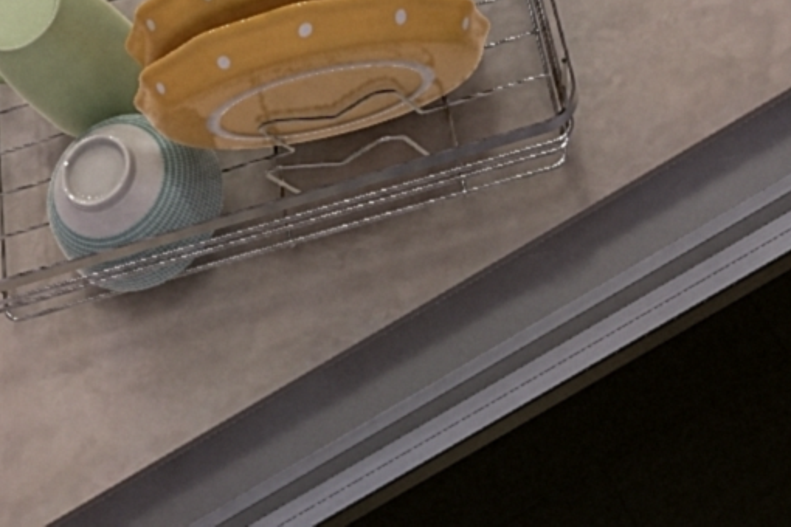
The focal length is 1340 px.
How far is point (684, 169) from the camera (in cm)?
81.9
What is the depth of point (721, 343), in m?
1.48
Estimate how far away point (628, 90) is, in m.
0.79
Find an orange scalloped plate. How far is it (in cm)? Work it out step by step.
Pixel: (388, 42)
Edge pixels: (142, 113), (486, 19)
Apparent span = √((486 - 142)² + (113 - 19)²) = 357 px
Physical span ≈ 18.8 cm
Distance = focal length × physical span / apparent span = 1340 × 18.8 / 357 = 70.6 cm
